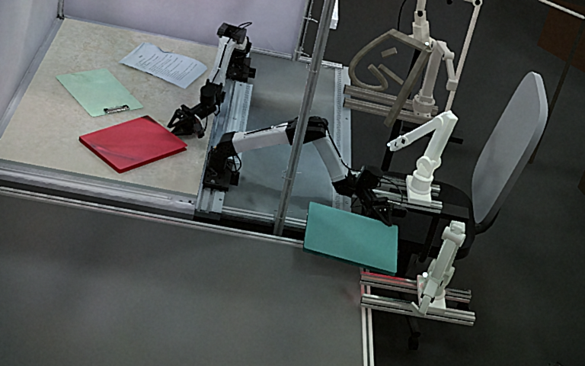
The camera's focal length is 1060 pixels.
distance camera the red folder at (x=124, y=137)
The depth is 3.77 m.
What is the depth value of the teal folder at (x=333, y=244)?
Depth: 3.40 m.
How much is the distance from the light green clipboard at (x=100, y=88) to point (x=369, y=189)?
They're about 1.15 m apart.
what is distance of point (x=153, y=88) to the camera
Depth: 4.13 m.
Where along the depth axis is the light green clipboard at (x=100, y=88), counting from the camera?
I'd say 4.05 m.
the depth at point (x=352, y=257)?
Point (x=352, y=257) sits about 3.38 m away.
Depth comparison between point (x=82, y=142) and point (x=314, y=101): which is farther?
The farther one is point (x=314, y=101).
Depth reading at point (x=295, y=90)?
That's 4.34 m.
